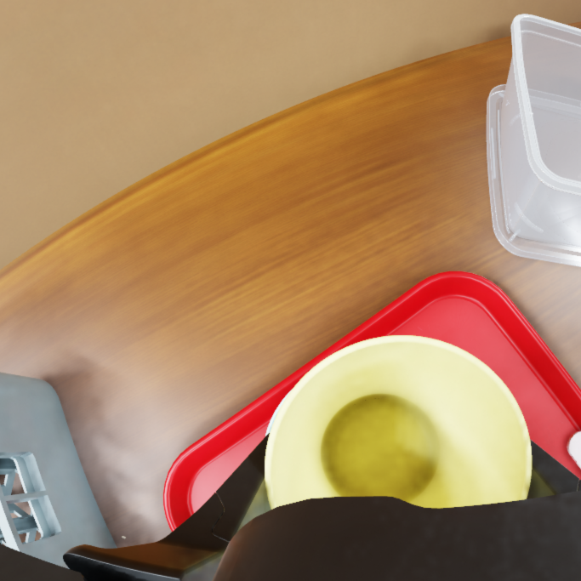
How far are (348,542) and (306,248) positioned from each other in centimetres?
31.9

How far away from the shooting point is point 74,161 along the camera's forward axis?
0.324 m

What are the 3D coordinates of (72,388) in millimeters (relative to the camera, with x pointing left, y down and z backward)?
(189, 82, -327)

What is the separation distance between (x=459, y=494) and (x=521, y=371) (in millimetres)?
181

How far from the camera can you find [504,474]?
11.2cm

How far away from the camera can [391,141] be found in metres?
0.361

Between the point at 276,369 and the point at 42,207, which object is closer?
the point at 276,369

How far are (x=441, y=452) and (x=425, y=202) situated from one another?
0.226 m

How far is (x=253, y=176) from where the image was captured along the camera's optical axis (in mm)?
366

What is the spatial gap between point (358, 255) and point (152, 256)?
0.572ft

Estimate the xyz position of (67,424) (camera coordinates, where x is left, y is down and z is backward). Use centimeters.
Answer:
(19.3, 11.1, -31.8)

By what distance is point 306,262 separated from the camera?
33.4cm

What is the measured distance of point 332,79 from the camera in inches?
14.77

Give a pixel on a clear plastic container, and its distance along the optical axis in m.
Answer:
(493, 141), 0.343 m

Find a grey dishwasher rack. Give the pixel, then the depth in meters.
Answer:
[38, 430], 0.278 meters

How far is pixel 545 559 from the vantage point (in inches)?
0.68

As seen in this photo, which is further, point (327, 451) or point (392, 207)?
point (392, 207)

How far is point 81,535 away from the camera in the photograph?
0.830 ft
